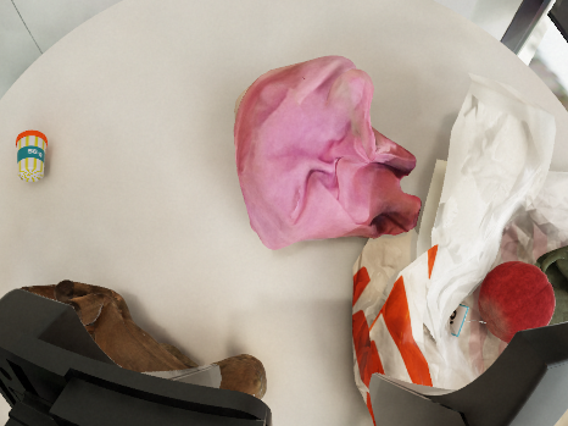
Is the pink bag at column 298, row 180 less than 6cm from the gripper's fingertips? Yes or no?
no
How far past the fingertips, in the pointing direction, is the striped cup at column 32, row 172 (cm)?
about 16.2cm
In the left-right direction, how far is the striped cup at column 32, row 172 from the fingers (cm)?
31.3cm to the left
The point at column 134, row 164 is the target. How far do I shift sideways and vertically to align (cm)?
18.3cm to the left / 6.1cm up
The gripper tips — how far from the point at column 301, row 327 (cm)?
about 12.2cm
Quick one: lateral offset from the jaws to the point at column 74, row 243 (cm)?
23.5cm to the left
Tell me whether the hand should shift up or down, as the wrist camera sees it, to point at the striped cup at column 32, row 172.
up
